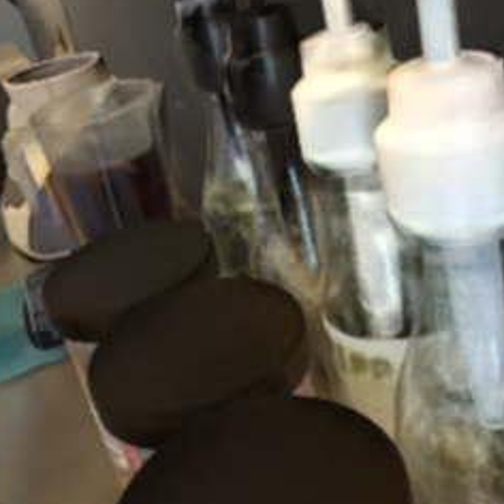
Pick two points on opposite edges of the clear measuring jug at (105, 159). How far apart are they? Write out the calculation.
Actual span: about 15.4 cm
Endpoints: (17, 184), (170, 142)
Span in pixels = sqrt((170 - 17)^2 + (184 - 142)^2) = 159 px
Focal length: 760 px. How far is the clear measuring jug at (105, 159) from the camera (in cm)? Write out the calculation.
Distance from the camera = focal length * actual span / span in pixels = 760 * 15.4 / 159 = 73.6 cm
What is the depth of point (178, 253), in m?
0.393
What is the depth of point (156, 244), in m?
0.408
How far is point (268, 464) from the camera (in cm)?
23.9
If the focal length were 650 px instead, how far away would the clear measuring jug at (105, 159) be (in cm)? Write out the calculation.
Distance from the camera = focal length * actual span / span in pixels = 650 * 15.4 / 159 = 63.0 cm
